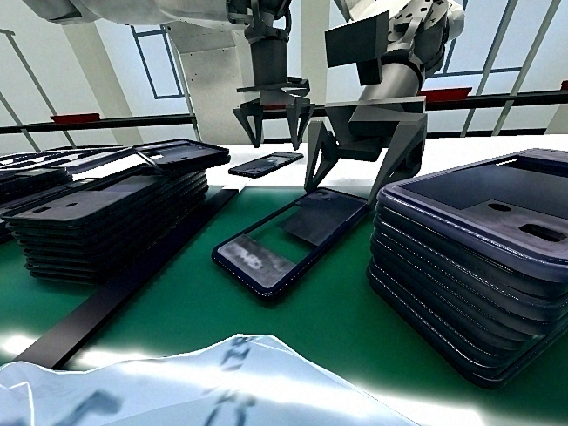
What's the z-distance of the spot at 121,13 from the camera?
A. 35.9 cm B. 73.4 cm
A. 35.9 cm
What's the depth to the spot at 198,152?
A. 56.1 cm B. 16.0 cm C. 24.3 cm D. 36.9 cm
C. 24.3 cm
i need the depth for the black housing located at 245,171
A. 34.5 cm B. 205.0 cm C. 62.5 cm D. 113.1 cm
A. 34.5 cm
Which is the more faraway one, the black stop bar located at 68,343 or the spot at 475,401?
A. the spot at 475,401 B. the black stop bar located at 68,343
B. the black stop bar located at 68,343
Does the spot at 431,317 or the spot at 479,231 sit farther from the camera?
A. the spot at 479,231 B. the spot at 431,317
B. the spot at 431,317
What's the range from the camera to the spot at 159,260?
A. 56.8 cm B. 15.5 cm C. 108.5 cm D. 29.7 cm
B. 15.5 cm
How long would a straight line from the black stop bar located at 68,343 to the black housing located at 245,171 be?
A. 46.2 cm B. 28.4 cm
B. 28.4 cm
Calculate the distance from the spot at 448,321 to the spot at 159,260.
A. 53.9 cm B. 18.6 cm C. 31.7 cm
B. 18.6 cm
